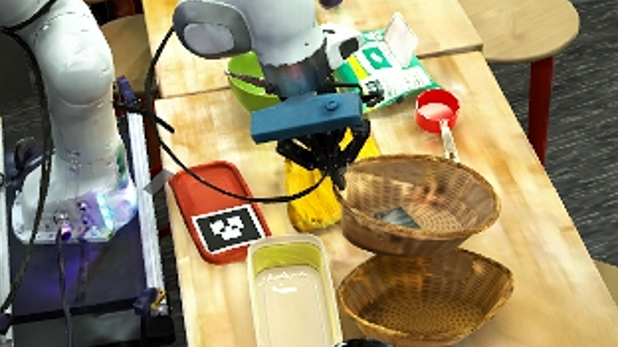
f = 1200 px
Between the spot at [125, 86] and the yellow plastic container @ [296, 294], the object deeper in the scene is the spot at [125, 86].
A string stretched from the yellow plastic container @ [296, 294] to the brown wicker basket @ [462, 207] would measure 0.3 m.
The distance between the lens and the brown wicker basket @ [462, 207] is 1.7 m.
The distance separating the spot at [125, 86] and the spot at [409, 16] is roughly 0.6 m.
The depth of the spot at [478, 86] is 2.2 m.
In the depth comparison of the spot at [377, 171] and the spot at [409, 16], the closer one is the spot at [377, 171].
